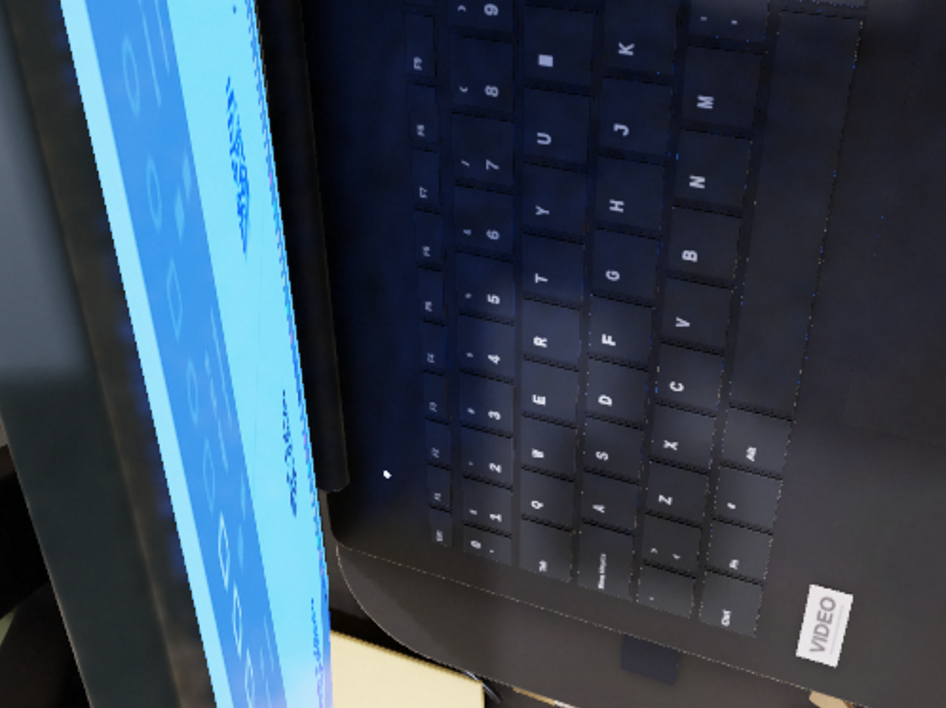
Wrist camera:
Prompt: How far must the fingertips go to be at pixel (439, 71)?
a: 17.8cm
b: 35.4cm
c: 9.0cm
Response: a: 17.8cm

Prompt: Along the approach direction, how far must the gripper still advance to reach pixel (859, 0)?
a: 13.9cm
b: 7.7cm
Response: a: 13.9cm

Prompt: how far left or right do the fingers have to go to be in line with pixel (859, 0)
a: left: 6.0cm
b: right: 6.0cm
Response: b: right: 6.0cm

